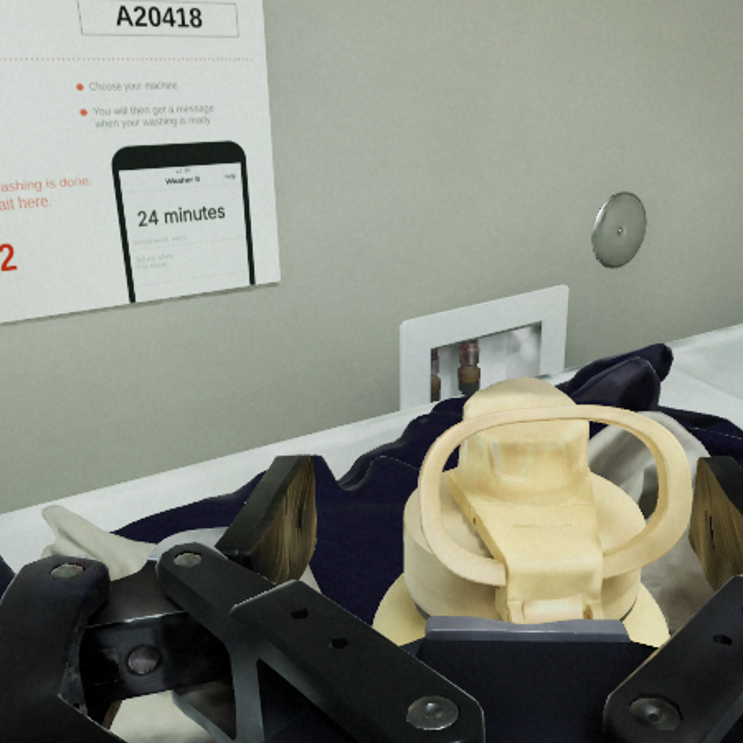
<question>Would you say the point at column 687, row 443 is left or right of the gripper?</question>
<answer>Right</answer>
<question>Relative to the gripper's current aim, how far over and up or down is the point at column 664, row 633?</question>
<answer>Right by 5.1 cm; down by 6.7 cm</answer>
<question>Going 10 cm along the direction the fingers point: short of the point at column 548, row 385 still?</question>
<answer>No</answer>
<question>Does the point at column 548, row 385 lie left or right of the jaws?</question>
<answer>Right</answer>
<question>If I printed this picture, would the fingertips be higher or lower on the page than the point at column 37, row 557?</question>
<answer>Higher</answer>
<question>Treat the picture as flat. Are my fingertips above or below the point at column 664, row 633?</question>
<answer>Above</answer>
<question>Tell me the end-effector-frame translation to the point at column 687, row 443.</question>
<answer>Right by 10.5 cm; down by 8.7 cm; forward by 20.3 cm</answer>
